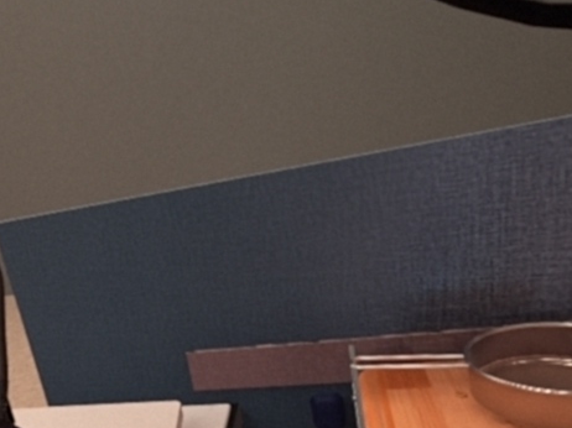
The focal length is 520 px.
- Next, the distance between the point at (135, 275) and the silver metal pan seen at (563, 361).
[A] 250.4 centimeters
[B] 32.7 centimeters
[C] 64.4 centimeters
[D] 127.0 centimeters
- [B] 32.7 centimeters
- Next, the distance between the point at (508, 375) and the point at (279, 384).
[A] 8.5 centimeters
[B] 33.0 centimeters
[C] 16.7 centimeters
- [C] 16.7 centimeters
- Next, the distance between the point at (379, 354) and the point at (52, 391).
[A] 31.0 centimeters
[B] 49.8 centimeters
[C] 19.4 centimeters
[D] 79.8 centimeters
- [A] 31.0 centimeters
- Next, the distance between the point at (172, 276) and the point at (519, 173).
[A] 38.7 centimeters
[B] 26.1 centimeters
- [B] 26.1 centimeters
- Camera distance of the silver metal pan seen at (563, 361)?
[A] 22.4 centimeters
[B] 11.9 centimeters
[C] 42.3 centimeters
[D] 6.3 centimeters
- [C] 42.3 centimeters
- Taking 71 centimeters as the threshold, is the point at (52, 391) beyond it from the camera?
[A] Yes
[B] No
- [B] No
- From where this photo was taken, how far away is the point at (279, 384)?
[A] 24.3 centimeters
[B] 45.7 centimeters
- [B] 45.7 centimeters
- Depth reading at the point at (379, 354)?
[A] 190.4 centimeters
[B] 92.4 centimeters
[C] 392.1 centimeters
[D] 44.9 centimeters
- [D] 44.9 centimeters
